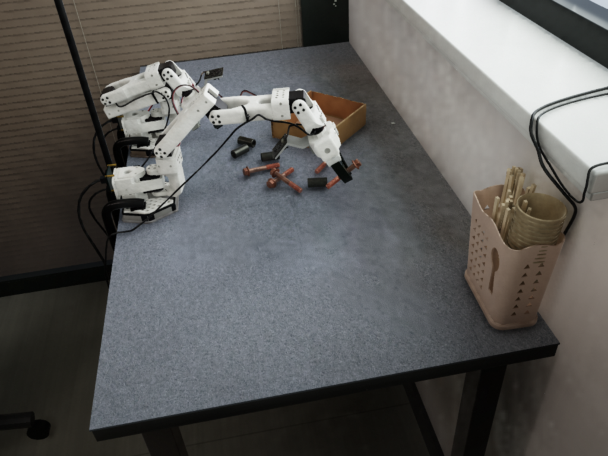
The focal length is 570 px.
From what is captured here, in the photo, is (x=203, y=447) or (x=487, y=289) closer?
(x=487, y=289)

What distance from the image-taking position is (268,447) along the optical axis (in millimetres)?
1462

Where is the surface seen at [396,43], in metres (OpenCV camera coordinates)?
(0.198, -0.396, 1.216)

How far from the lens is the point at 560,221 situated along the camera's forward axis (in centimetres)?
64.8

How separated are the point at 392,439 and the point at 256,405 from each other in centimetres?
87.2

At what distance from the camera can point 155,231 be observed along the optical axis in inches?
38.37

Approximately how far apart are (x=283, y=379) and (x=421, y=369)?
0.17 meters

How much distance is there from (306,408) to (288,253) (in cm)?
78.4

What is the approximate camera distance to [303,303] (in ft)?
2.68

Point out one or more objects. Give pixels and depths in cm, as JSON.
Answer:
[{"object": "basket", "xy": [506, 278], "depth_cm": 69.7}, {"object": "black cable", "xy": [571, 97], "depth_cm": 69.7}]

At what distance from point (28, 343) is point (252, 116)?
1.31m

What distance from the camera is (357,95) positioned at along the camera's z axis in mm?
1356

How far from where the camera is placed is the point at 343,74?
4.787 feet

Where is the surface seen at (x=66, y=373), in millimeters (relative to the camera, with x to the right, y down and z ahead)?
(-709, 435, 1691)

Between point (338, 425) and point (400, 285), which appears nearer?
point (400, 285)

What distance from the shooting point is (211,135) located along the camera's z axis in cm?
123.8

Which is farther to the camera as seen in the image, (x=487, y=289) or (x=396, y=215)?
(x=396, y=215)

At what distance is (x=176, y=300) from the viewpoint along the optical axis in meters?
0.84
